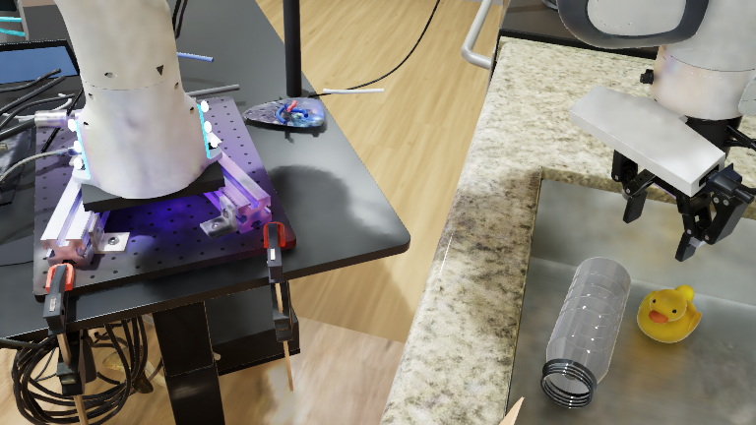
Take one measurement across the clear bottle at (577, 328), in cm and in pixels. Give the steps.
True size: about 6.7 cm
Opposite edges: (556, 323), (616, 340)
Size in pixels = sqrt((616 - 556)^2 + (340 - 323)^2) = 62 px
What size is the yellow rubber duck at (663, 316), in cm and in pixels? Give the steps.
True size: about 7.2 cm
Opposite edges: (637, 321), (696, 310)
Size in pixels = sqrt((696 - 637)^2 + (321 - 310)^2) = 60 px
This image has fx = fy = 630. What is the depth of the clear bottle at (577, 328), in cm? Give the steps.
Distance from the camera = focal length * true size / size in pixels = 630 * 6.7 / 62 = 68.1 cm
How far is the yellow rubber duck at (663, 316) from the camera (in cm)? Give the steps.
Distance from the camera = focal length * true size / size in pixels = 630 * 7.2 / 60 = 75.6 cm
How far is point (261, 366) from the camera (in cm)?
157.2
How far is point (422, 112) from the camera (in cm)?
262.1
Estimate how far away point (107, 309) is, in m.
0.726
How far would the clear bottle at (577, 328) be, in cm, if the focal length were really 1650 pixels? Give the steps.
Distance from the camera = focal length * true size / size in pixels = 1650 * 6.7 / 62 = 178.3 cm
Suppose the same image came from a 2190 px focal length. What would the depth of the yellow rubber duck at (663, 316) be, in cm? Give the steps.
Distance from the camera = focal length * true size / size in pixels = 2190 * 7.2 / 60 = 262.8 cm
